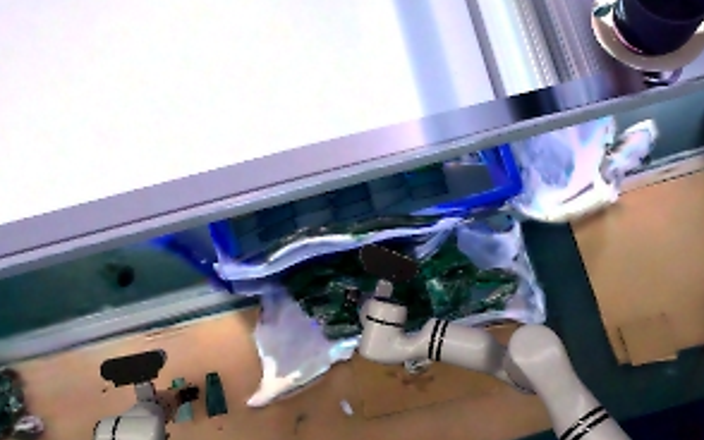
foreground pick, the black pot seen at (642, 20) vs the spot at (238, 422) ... The black pot seen at (642, 20).
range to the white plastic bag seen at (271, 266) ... 1.20 m.
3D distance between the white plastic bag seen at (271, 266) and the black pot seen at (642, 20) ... 0.72 m.
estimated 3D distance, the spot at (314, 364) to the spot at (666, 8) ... 0.85 m.
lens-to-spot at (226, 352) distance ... 1.28 m.
